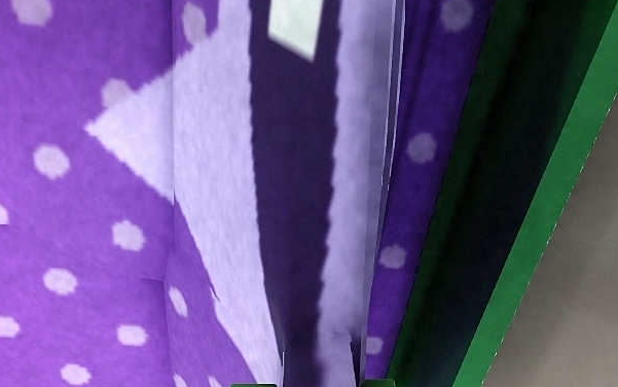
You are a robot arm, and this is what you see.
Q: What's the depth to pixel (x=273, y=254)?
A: 10.2 centimeters.
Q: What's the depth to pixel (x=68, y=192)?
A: 14.6 centimeters.
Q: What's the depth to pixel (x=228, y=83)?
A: 11.0 centimeters.
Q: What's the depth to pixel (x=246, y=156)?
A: 11.0 centimeters.
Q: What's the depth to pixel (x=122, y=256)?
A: 15.3 centimeters.
